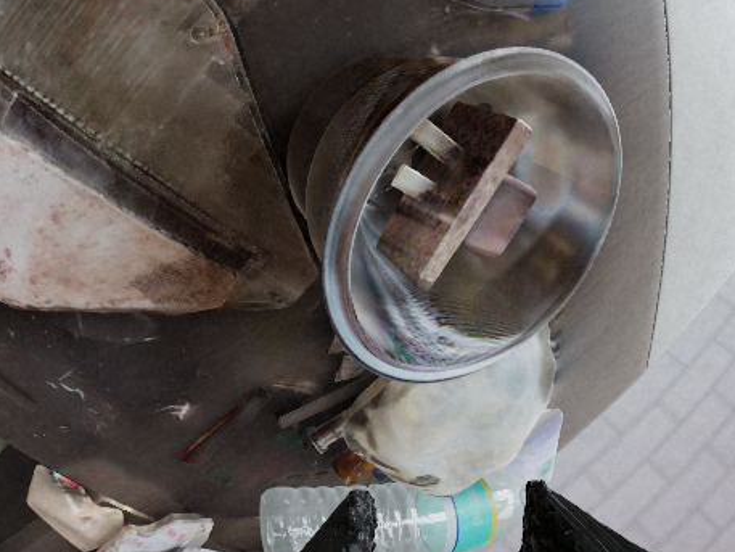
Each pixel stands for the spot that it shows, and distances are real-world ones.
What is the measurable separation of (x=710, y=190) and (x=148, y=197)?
0.599 metres

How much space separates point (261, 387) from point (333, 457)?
0.378ft

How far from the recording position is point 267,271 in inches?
8.60

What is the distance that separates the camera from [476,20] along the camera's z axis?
0.210 m

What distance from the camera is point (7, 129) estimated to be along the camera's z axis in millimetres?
133

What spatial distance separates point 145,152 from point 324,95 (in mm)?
82

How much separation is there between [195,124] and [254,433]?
0.738 feet

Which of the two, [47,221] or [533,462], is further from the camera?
[533,462]

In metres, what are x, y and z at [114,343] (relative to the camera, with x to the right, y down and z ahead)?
(-0.142, 0.039, 0.222)

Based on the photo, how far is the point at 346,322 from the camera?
144 mm

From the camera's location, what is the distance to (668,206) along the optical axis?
408 mm

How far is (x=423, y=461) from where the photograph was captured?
0.277 meters

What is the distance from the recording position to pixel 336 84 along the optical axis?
187 mm

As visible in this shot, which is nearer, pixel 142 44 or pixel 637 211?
pixel 142 44

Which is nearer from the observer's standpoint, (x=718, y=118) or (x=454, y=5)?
(x=454, y=5)

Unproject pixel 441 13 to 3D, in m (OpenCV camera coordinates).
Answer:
(0.036, -0.136, 0.201)

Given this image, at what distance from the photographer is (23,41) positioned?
0.389 feet
